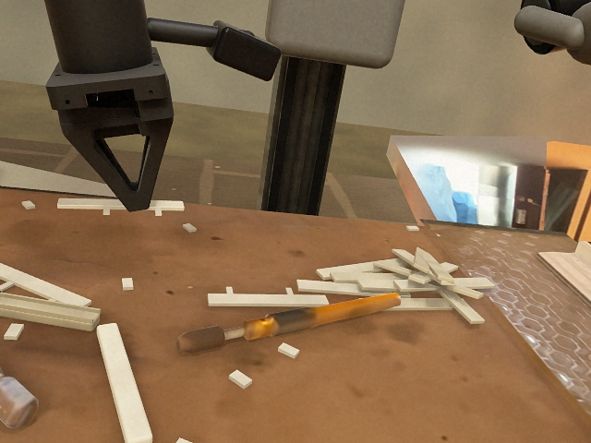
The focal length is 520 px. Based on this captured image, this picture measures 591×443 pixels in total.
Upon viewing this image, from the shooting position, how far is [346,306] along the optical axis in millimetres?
361

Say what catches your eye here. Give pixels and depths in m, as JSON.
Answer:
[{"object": "white tabbed strip", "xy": [295, 298], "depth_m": 0.374}, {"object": "white plastic strip", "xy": [71, 202], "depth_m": 0.364}]

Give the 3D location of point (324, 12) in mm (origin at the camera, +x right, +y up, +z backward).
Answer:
(36, 260, -650)

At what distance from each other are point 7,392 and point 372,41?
578 mm

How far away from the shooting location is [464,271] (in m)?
0.453

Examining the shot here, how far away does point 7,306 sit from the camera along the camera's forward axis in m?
0.308

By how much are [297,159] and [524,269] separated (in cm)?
45.1

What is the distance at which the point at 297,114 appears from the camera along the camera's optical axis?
0.833m

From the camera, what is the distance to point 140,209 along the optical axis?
0.374 metres

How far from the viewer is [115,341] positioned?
0.296 m

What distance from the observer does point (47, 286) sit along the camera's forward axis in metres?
0.341

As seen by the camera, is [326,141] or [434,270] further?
[326,141]

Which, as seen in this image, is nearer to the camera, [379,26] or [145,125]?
[145,125]

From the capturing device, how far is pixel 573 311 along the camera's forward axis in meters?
0.418

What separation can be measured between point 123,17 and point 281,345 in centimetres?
21.6

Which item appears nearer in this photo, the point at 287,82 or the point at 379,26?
the point at 379,26

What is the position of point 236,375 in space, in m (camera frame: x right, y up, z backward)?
(-0.033, -0.086, -0.294)

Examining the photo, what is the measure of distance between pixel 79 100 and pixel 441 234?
36.0 centimetres
